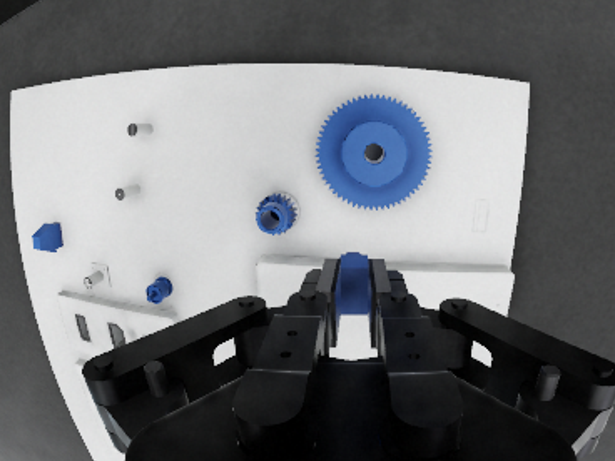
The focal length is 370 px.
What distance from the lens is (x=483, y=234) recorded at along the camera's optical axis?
0.201m

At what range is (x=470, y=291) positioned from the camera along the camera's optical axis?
19.7 cm

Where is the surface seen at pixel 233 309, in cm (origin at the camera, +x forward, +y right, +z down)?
(10.8, -2.2, 2.3)

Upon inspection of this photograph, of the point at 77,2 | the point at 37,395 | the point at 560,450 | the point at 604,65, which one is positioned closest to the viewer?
the point at 560,450

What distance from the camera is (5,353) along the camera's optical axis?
32.1 centimetres

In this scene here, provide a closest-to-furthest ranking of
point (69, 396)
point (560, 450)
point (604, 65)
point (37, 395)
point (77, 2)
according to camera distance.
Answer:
point (560, 450)
point (604, 65)
point (77, 2)
point (69, 396)
point (37, 395)

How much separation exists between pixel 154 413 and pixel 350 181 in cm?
15.1

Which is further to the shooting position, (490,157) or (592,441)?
(490,157)

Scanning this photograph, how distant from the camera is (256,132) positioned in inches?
8.14

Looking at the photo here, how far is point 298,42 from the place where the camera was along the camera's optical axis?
0.647ft

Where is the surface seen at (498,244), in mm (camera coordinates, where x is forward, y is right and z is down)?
(201, 113, 10)

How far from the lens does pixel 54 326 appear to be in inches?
10.94

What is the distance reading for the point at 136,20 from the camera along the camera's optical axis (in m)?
0.208

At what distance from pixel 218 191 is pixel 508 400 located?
187 millimetres

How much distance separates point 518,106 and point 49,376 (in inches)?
18.73

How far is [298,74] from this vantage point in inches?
7.66

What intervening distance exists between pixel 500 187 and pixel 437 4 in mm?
116

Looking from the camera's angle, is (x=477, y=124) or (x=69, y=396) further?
(x=69, y=396)

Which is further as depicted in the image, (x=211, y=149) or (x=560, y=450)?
(x=211, y=149)

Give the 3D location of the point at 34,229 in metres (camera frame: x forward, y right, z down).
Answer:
(0.255, -0.230, 0.003)

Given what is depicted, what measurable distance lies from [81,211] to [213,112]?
5.07 inches

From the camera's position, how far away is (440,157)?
0.194 meters

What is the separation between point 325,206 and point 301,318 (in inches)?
4.94
